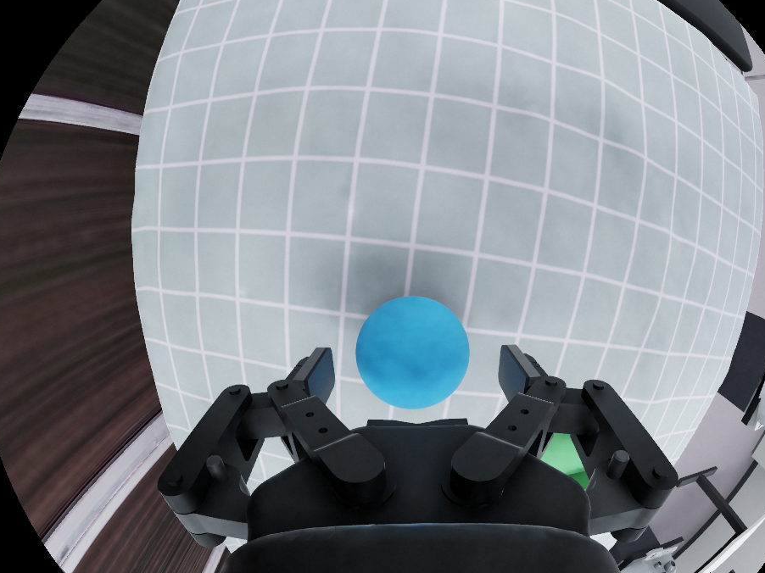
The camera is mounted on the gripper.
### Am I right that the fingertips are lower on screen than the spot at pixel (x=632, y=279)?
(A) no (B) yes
B

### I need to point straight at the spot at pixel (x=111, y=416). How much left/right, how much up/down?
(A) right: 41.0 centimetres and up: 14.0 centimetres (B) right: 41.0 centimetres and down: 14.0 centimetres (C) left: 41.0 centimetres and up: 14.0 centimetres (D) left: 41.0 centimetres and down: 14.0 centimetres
D

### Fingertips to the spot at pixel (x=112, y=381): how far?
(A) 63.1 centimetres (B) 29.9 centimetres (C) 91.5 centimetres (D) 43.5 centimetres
D

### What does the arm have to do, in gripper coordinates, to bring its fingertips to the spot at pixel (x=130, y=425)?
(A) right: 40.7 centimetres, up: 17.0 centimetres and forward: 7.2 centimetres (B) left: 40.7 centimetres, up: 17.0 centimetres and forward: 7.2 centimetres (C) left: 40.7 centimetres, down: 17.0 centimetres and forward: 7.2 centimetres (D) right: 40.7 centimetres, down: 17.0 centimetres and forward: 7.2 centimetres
C

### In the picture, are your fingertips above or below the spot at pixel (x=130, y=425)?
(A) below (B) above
B

